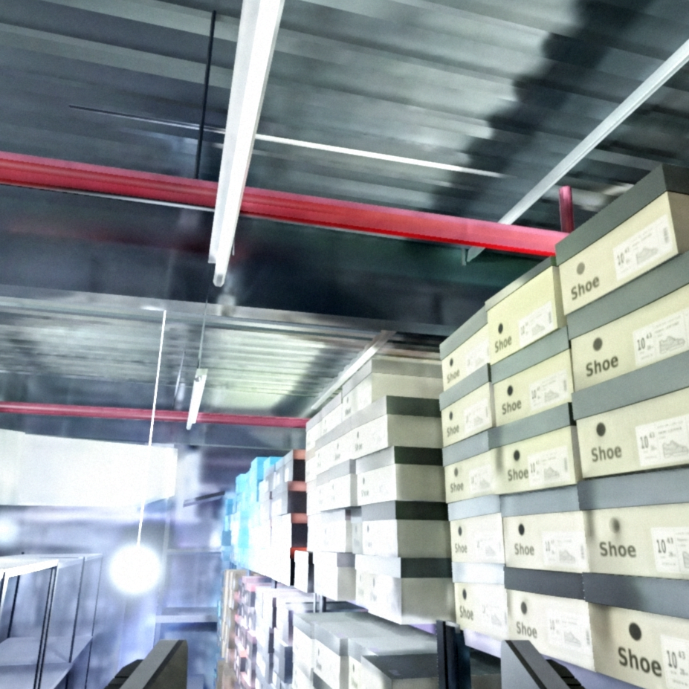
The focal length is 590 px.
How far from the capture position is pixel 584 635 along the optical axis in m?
0.789

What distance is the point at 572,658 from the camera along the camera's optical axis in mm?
807

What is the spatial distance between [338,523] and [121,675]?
1.690m

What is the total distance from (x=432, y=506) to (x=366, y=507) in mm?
226

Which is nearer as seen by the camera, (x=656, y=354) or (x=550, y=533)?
(x=656, y=354)

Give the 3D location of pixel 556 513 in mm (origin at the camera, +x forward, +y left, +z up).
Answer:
(866, -311, -248)

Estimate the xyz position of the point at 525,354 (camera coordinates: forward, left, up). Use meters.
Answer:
(0.979, -0.301, -0.016)

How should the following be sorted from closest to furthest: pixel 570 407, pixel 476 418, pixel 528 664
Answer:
pixel 528 664 < pixel 570 407 < pixel 476 418

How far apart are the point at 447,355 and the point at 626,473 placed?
23.39 inches

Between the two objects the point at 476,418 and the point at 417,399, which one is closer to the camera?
the point at 476,418

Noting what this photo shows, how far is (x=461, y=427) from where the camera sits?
1.179 m

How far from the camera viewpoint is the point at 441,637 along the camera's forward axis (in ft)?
3.641

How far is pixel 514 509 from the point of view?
969 millimetres

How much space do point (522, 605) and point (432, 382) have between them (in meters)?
0.739

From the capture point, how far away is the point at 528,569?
3.028 feet

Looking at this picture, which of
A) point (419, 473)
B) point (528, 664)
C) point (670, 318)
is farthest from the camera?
point (419, 473)

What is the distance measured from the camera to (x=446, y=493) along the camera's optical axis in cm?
123.2

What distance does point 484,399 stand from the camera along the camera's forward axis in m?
1.092

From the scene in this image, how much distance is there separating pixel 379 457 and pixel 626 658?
70.8cm

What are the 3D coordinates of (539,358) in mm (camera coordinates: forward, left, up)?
(936, -311, -23)

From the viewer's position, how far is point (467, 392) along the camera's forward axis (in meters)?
1.159

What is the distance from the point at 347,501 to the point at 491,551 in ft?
1.803
